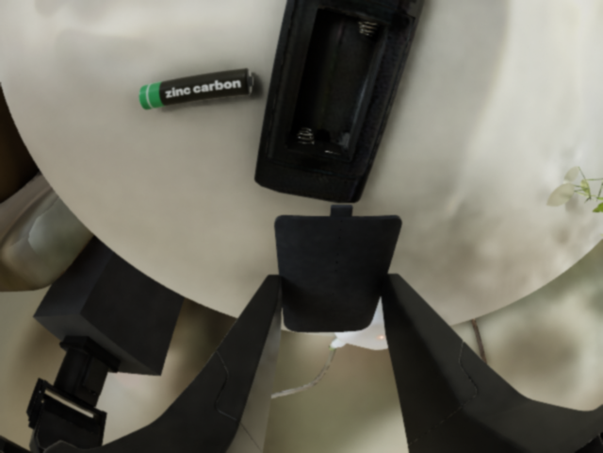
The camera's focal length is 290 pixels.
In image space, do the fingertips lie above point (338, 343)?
yes
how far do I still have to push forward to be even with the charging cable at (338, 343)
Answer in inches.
2.0
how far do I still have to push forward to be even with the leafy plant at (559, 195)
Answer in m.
0.027
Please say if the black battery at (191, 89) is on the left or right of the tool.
left
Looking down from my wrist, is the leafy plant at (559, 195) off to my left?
no
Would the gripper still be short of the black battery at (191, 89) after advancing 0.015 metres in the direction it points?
yes
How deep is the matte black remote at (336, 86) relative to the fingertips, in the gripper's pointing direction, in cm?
3.7
